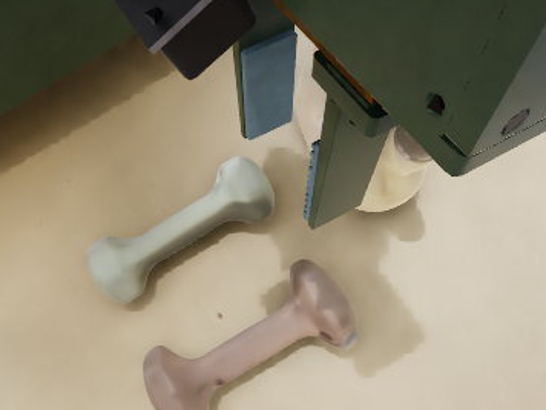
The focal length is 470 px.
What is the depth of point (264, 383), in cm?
37.9
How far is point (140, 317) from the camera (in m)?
0.401
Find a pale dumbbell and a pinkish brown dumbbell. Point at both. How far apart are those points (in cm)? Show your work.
Pale dumbbell: pixel (129, 266), depth ~ 36.3 cm
Pinkish brown dumbbell: pixel (319, 314), depth ~ 32.1 cm
Difference in the image plane ~ 14.4 cm
Depth difference = 36.3 - 32.1 = 4.2 cm
Distance = sqrt(difference in the image plane**2 + depth difference**2) = sqrt(14.4**2 + 4.2**2) = 15.0 cm
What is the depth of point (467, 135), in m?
0.078
